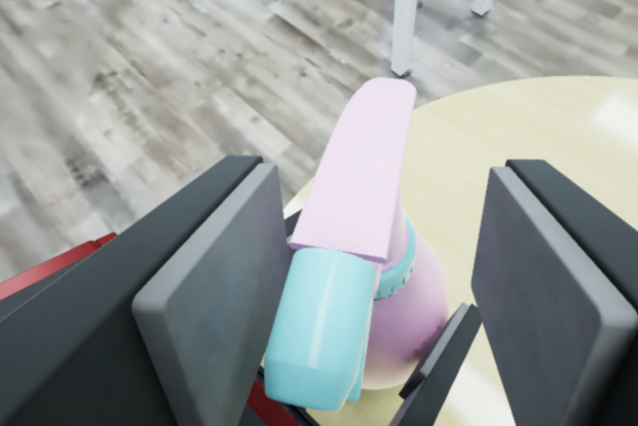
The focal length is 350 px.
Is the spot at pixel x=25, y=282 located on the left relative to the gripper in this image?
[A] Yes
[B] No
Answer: [A]
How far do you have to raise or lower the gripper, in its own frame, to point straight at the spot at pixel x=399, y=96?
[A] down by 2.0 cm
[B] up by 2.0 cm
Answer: [B]
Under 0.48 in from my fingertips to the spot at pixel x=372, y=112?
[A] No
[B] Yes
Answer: [A]
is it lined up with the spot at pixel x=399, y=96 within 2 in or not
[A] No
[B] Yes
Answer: [B]
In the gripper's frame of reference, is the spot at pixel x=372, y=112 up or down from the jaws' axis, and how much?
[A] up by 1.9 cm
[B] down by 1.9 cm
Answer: [A]
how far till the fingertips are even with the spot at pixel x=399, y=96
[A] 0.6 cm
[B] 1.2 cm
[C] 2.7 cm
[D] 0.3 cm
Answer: [C]
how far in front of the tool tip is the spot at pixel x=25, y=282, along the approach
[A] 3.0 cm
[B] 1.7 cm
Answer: [B]
